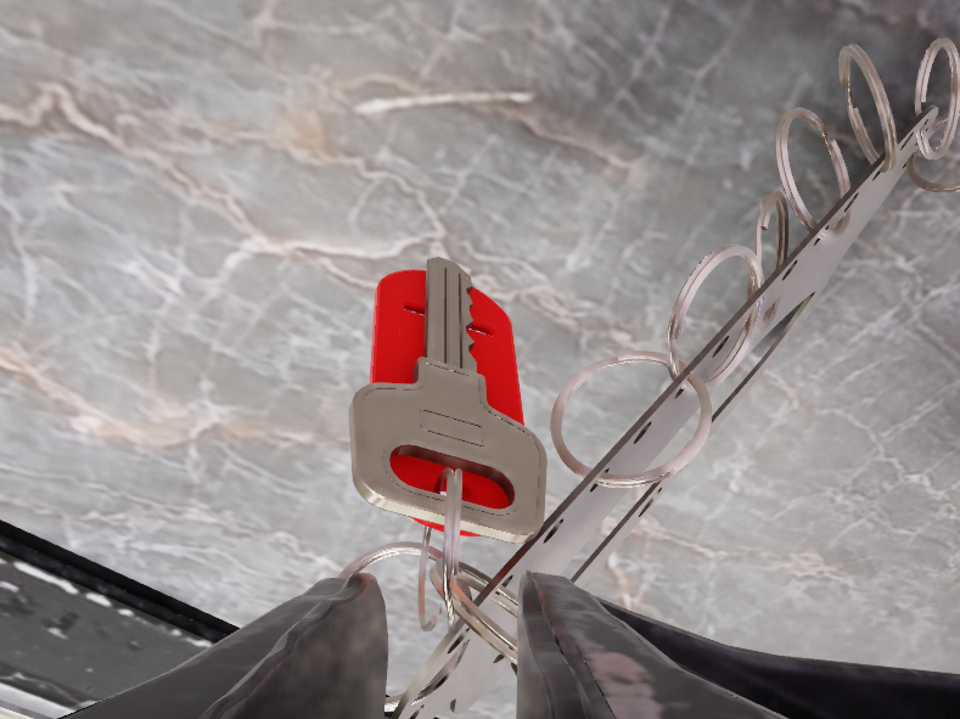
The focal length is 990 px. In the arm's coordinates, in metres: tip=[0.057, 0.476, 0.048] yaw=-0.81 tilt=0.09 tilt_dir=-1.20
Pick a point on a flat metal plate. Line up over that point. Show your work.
Flat metal plate: at (473, 649)
Going straight down, the gripper lands at: (416, 63)
Offset right in the picture ~ 0.005 m
Offset up in the picture ~ -0.049 m
Picture right, in the arm's axes = (cos(yaw), sin(yaw)) = (cos(-0.81), sin(-0.81)) = (0.689, -0.724)
Picture up, in the arm's axes = (-sin(yaw), cos(yaw)) = (0.724, 0.689)
Move = offset right * picture right + offset up * picture up = 0.005 * (0.689, -0.724) + (-0.049) * (0.724, 0.689) = (-0.032, -0.037) m
New position = tip + move = (0.057, 0.476) + (-0.032, -0.037) = (0.025, 0.439) m
Length of the move = sqrt((-0.032)**2 + (-0.037)**2) = 0.049 m
Lined up before the move (within 0.02 m)? 0.049 >= 0.02, so no
